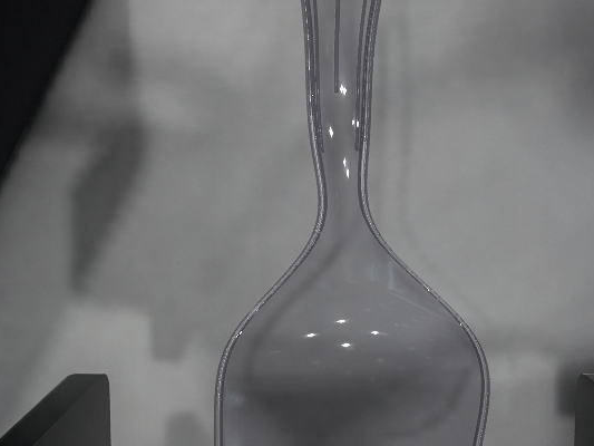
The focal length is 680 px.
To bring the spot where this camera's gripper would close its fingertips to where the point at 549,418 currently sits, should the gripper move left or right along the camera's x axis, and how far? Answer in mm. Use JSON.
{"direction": "right", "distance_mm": 46}

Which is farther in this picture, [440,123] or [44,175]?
[44,175]

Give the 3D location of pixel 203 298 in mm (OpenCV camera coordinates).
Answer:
(-22, 18, 160)

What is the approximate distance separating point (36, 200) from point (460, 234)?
103mm

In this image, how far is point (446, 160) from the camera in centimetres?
14.6

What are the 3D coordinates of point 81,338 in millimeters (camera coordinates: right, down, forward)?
(-53, 28, 167)

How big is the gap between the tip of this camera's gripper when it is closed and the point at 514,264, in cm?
4.7

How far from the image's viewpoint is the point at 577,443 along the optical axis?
12.3 cm

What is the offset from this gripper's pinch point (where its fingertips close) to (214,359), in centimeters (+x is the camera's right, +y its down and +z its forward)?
(-2.7, -0.4, 2.3)

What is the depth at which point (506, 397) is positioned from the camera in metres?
0.145

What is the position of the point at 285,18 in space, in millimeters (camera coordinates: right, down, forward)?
(-3, -46, 152)

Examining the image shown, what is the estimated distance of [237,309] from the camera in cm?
15.8

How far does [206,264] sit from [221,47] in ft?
0.165

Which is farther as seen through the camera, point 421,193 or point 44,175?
point 44,175

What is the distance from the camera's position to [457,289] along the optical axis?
0.481ft

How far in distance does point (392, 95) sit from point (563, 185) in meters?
0.040

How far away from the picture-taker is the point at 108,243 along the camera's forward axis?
0.165 meters

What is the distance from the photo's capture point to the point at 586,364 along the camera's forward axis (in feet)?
0.464

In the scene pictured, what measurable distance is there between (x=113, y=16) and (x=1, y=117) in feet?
0.115

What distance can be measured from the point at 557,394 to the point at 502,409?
12 millimetres

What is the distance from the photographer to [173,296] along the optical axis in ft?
0.530

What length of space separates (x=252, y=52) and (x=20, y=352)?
0.311 ft

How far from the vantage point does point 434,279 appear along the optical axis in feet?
0.484
